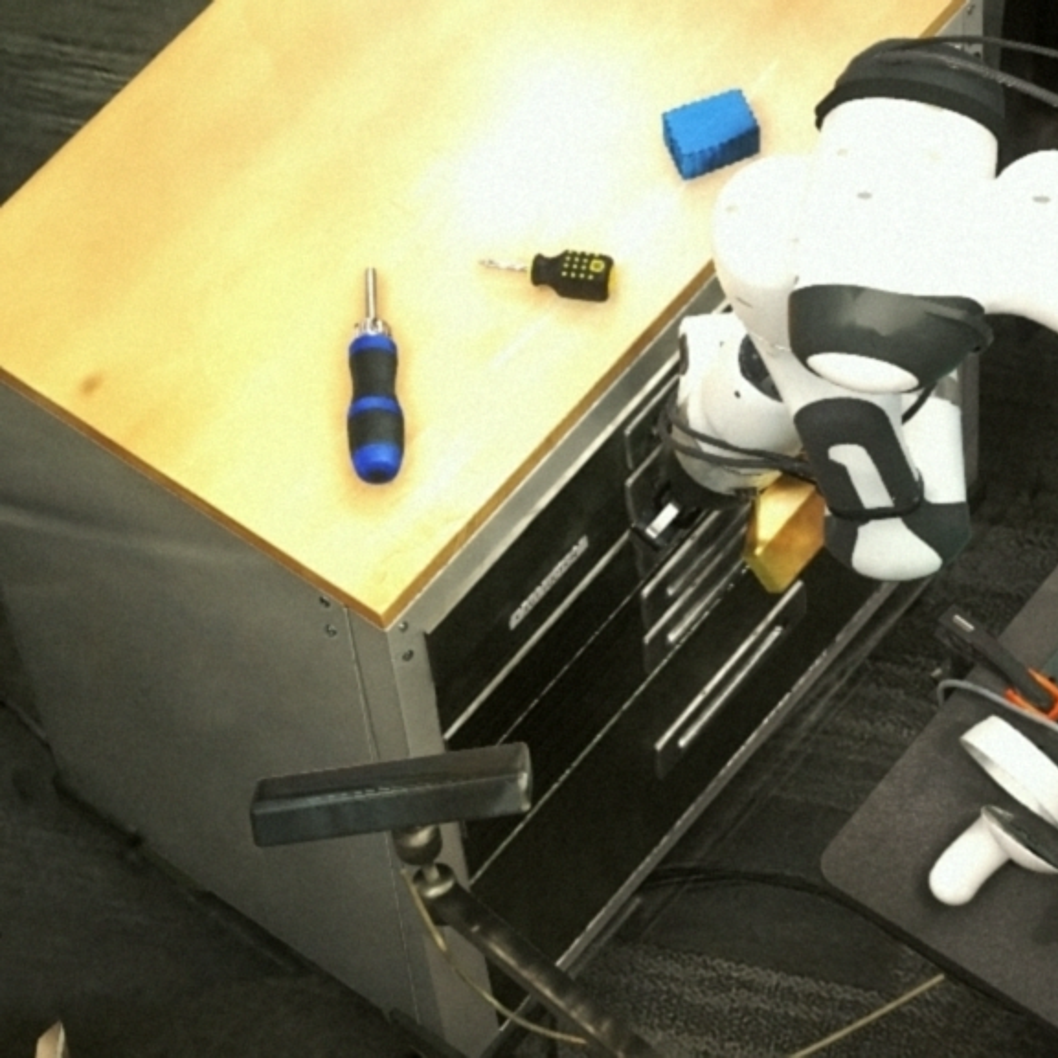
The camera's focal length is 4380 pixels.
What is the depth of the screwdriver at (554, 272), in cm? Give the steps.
Real size ≈ 10.2 cm
Edges: (477, 263), (615, 280)
Size in pixels = √((615 - 477)² + (280 - 263)²) = 139 px
Depth = focal length × real size / size in pixels = 4380 × 10.2 / 139 = 321.4 cm
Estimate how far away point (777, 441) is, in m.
2.98
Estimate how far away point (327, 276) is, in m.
3.17
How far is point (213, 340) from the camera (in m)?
3.14
